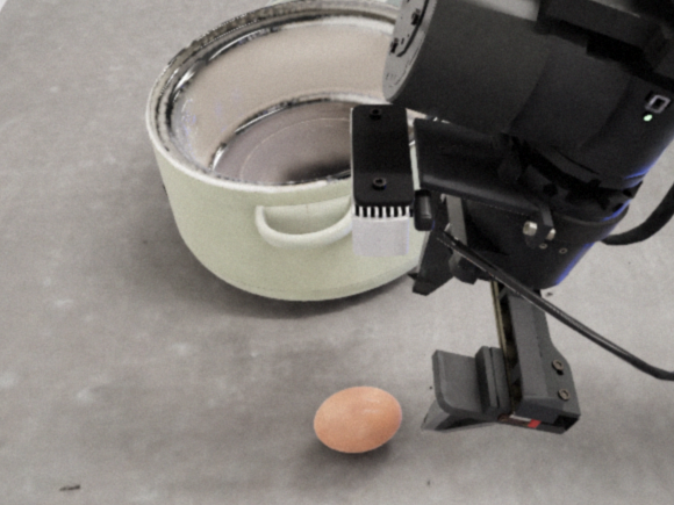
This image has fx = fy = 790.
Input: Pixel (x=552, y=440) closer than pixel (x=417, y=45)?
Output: No.
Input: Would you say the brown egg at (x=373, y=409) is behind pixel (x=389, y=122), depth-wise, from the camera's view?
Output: Yes.
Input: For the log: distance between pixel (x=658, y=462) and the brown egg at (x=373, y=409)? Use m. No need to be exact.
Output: Approx. 0.18 m.
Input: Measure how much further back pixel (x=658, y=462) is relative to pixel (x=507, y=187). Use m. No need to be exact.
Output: Approx. 0.19 m.
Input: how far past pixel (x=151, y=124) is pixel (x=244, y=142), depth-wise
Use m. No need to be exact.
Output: Approx. 0.12 m.
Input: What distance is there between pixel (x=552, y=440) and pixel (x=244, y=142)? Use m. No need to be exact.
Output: Approx. 0.36 m.
